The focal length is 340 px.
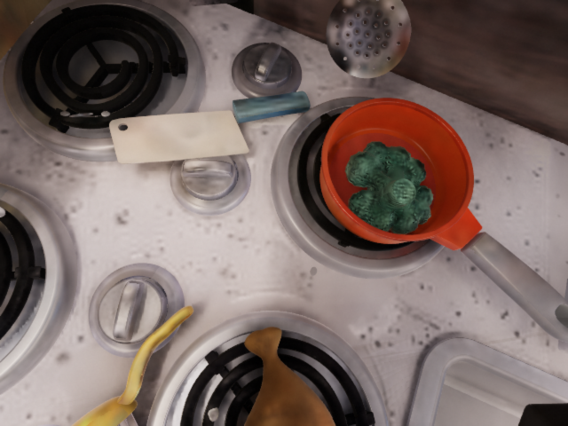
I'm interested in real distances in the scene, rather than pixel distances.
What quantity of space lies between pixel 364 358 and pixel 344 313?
0.028 metres

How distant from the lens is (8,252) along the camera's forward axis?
7.60 inches

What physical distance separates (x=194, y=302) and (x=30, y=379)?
9.5cm

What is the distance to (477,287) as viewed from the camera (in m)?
0.229

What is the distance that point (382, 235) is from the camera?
0.183m

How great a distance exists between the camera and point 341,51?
198mm

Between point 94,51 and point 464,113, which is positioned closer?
point 94,51

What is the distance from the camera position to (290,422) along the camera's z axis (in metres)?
0.152

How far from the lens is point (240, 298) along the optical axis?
0.696ft

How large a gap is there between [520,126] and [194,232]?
0.873ft

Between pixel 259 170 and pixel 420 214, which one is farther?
pixel 259 170

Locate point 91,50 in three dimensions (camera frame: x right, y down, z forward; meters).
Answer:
(-0.137, -0.116, 0.242)

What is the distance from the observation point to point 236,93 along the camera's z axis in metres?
0.258

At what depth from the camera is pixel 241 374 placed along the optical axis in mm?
181

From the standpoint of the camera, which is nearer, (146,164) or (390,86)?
(146,164)

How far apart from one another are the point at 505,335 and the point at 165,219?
0.766ft

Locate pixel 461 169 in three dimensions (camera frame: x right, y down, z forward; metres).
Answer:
(0.108, -0.026, 0.206)
